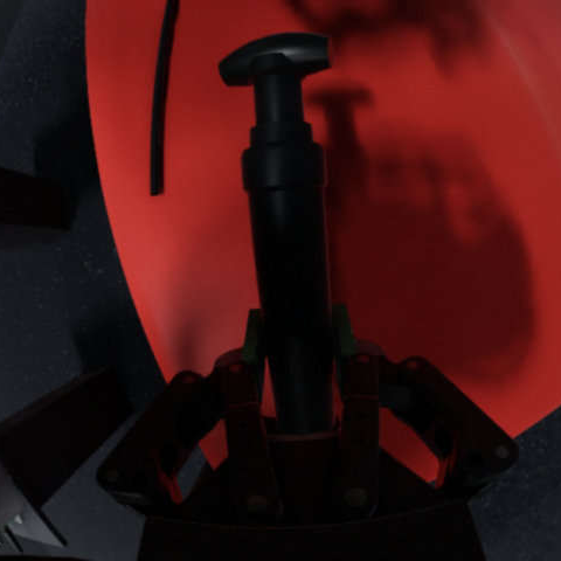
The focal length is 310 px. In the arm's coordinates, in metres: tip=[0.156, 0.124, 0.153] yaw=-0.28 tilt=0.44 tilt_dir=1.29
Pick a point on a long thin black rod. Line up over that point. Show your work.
Long thin black rod: at (170, 5)
Where the gripper would land: (297, 306)
Gap right in the picture ~ -0.102 m
Gap up in the picture ~ 0.281 m
Picture right, in the arm's axes = (cos(yaw), sin(yaw)) = (cos(-0.28), sin(-0.28)) = (0.961, -0.276)
Picture up, in the arm's axes = (-sin(yaw), cos(yaw)) = (0.276, 0.961)
Move = gap right * picture right + gap up * picture up = -0.102 * (0.961, -0.276) + 0.281 * (0.276, 0.961) = (-0.020, 0.298) m
New position = tip + move = (0.156, 0.124) + (-0.020, 0.298) = (0.136, 0.422) m
Length of the move = sqrt((-0.020)**2 + 0.298**2) = 0.299 m
Lined up to begin with (within 0.02 m)? 0.299 >= 0.02, so no
